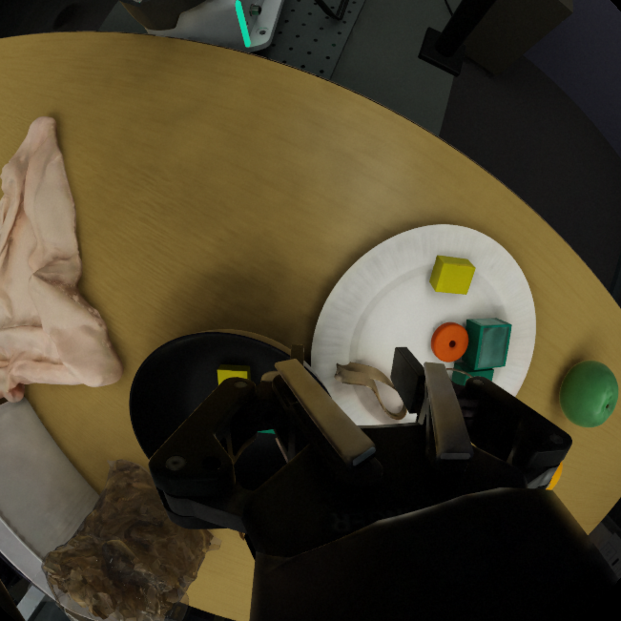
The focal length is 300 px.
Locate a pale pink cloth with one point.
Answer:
(8,329)

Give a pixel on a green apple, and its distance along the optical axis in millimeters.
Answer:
(593, 393), 209 millimeters

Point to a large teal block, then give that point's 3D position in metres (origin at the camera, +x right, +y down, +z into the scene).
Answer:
(492,352), at (0.162, 0.039, 0.228)

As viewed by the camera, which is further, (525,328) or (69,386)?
(69,386)

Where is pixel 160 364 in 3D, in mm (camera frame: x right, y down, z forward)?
(-121, 45, 217)

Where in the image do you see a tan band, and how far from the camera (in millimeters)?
(357, 372), 243 millimeters

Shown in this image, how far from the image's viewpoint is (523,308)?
234 mm

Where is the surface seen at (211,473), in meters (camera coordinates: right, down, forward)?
(-0.025, 0.043, 0.066)

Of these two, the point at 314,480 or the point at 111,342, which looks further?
the point at 111,342

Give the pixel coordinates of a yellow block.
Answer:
(455, 269)

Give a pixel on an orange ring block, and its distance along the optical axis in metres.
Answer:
(453, 335), 0.241 metres

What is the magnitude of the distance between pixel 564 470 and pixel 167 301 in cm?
60.9

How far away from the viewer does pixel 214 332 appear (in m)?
0.184

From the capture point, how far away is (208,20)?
7.28 inches

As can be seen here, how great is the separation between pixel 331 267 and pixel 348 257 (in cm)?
1.7

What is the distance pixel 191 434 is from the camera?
3.15 inches

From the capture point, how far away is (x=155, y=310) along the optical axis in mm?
251

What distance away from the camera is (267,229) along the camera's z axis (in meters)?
0.236

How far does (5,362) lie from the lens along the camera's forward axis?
24.2cm

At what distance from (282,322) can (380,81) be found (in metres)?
0.333

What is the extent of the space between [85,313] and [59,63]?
1.125 feet

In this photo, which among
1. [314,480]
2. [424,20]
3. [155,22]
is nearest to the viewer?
[314,480]

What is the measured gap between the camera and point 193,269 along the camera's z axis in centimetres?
24.3
